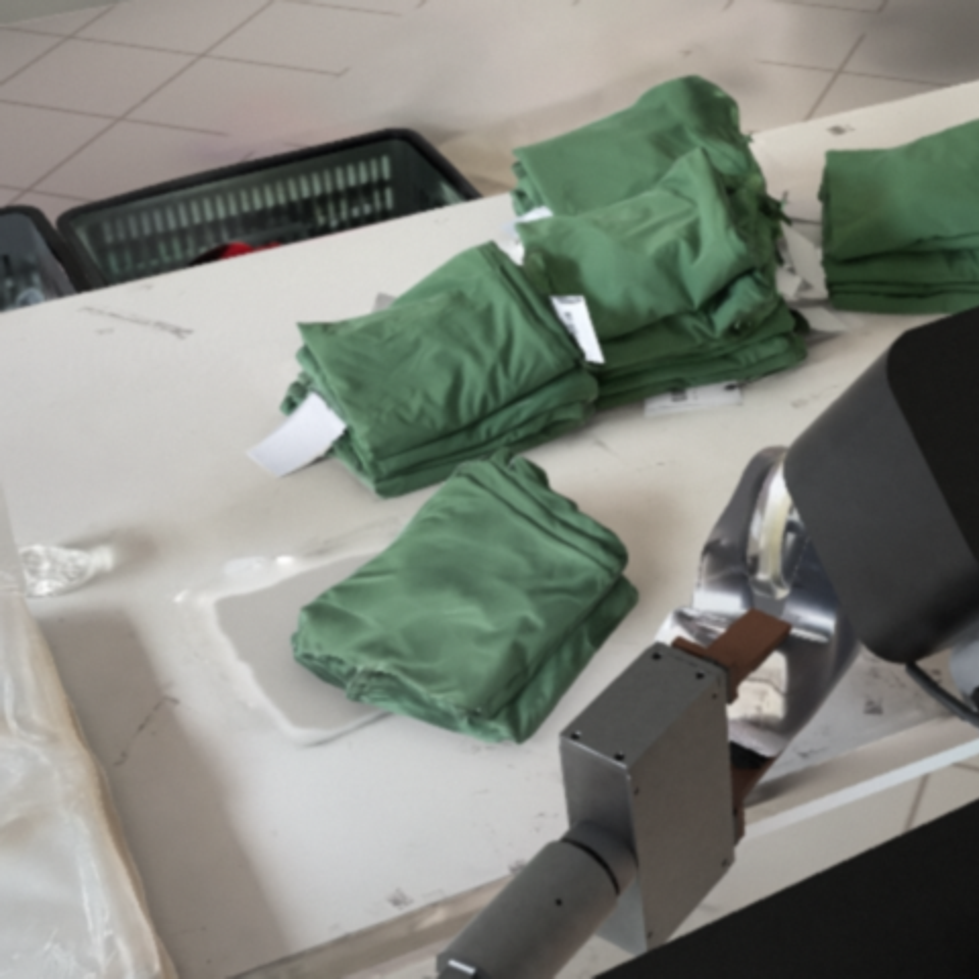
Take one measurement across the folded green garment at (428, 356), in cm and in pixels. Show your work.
Real span ≈ 19.2 cm
Opposite edges: (330, 399), (569, 295)
Span in pixels = √((569 - 330)² + (399 - 295)²) = 261 px
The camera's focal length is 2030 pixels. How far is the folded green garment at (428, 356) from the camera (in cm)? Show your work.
Depth = focal length × real span / span in pixels = 2030 × 19.2 / 261 = 149.3 cm
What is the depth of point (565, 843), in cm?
100.3
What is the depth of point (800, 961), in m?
0.60
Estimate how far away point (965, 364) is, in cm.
49.1
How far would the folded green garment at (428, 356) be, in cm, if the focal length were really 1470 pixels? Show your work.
Depth = focal length × real span / span in pixels = 1470 × 19.2 / 261 = 108.1 cm
